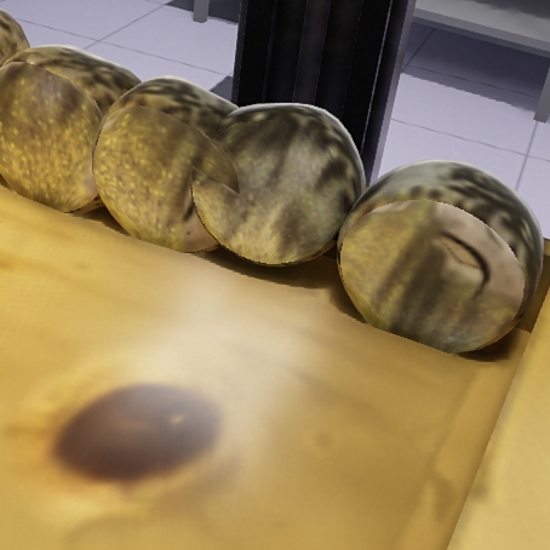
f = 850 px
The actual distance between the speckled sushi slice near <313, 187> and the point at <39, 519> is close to 3.5 inches.
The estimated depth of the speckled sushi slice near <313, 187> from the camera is 7.4 inches.
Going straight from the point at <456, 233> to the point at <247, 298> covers 2.0 inches.
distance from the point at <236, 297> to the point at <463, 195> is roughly 2.2 inches
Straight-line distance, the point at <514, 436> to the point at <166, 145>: 4.2 inches.
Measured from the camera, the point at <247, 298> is 7.7 inches away.
